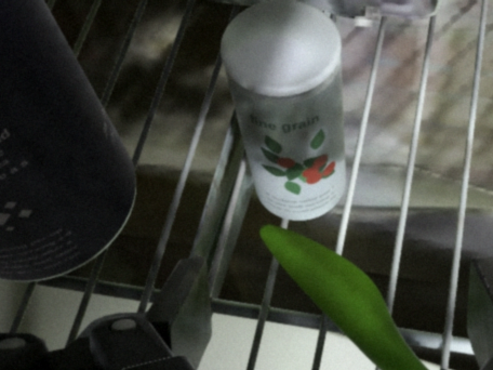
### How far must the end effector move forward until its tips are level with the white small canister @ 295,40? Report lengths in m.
Roughly 0.082 m

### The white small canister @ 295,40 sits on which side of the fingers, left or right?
Left

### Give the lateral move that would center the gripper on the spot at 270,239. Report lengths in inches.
Left by 1.2 in

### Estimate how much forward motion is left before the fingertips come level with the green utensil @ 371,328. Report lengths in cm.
Roughly 8.1 cm

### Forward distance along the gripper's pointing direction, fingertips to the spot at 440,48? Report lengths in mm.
Roughly 382 mm

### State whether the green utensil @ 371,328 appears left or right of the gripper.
Right

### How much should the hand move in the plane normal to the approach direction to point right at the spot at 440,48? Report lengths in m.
Right by 0.075 m; up by 0.032 m

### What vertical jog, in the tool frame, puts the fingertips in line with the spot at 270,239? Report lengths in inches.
Down by 1.1 in

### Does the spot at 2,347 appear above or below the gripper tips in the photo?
Below

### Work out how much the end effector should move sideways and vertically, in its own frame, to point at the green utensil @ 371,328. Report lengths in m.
Right by 0.012 m; down by 0.051 m

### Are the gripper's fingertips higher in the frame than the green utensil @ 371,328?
Yes

